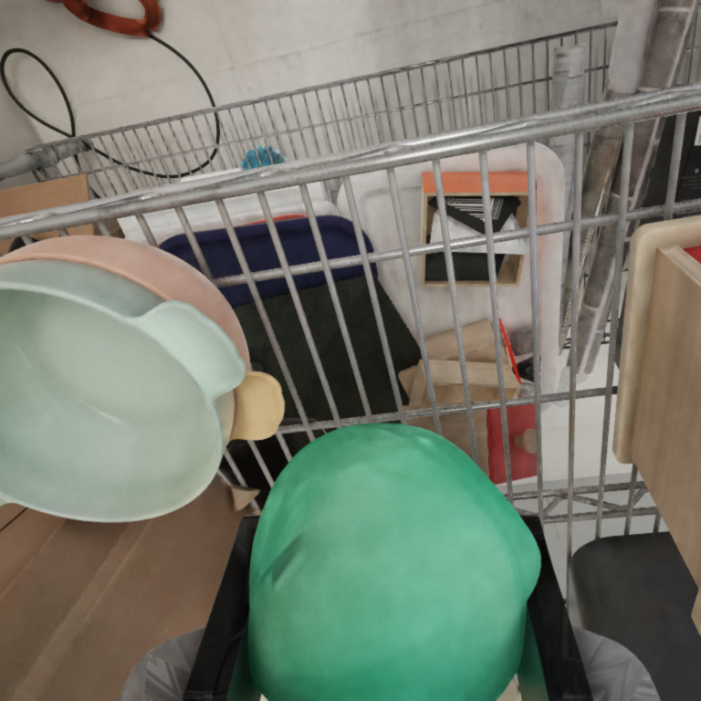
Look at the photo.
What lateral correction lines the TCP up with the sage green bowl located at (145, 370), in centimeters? 12 cm to the left
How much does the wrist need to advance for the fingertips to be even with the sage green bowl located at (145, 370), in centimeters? 11 cm
